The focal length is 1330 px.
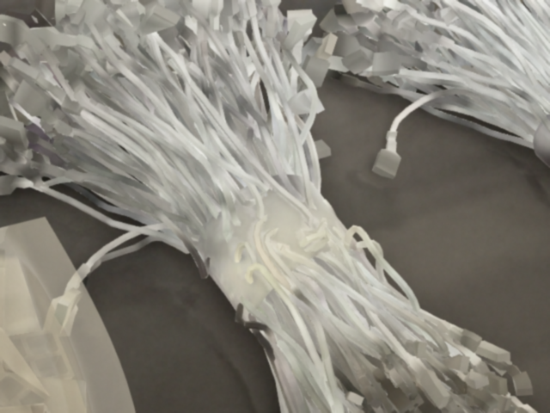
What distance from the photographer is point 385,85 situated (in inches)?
17.17

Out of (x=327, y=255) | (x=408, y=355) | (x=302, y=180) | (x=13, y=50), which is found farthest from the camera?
(x=13, y=50)

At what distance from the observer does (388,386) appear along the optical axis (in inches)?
12.15

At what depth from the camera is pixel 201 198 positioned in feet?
1.176

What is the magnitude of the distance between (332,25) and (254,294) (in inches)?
5.10

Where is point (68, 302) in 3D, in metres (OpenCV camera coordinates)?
(-0.051, 0.023, 0.325)

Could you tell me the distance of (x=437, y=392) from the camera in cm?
30.6

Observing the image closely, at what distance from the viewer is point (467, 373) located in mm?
313

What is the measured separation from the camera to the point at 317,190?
0.372m

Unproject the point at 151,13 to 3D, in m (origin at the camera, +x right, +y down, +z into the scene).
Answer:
(-0.033, -0.051, 0.354)

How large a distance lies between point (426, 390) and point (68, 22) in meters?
0.148

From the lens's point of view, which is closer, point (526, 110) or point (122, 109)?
point (122, 109)

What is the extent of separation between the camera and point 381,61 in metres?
0.418

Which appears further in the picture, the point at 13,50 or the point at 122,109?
the point at 13,50

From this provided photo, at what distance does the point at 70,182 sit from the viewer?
398 millimetres

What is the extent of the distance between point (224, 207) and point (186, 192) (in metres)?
0.012

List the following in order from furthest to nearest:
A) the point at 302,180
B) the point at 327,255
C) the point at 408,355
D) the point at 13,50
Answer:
the point at 13,50 > the point at 302,180 > the point at 327,255 > the point at 408,355

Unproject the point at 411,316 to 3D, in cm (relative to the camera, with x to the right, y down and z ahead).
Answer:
(3.3, 2.6, 32.2)

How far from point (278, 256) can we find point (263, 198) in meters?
0.020

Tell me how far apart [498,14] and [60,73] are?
0.441 ft

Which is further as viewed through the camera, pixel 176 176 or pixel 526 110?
pixel 526 110

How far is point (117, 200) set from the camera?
0.382 m

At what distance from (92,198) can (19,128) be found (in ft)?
0.115
